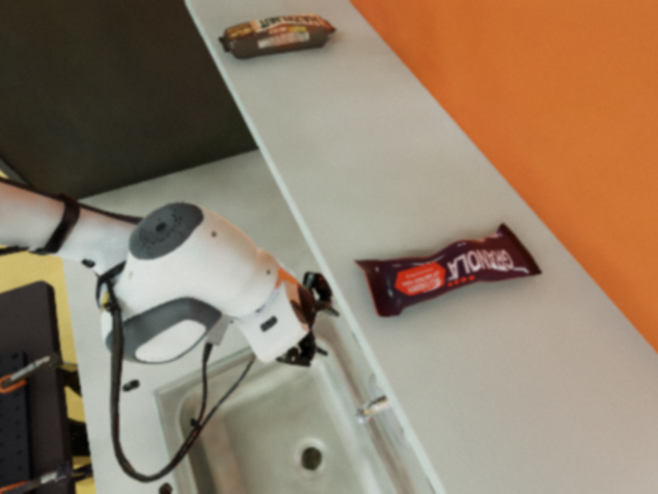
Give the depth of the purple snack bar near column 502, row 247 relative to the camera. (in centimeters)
27 cm
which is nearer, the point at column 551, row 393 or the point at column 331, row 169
The point at column 551, row 393
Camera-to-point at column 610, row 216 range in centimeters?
25 cm
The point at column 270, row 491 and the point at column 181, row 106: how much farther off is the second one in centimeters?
12 cm
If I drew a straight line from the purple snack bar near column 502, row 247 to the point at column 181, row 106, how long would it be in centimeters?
81 cm
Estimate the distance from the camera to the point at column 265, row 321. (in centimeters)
42 cm
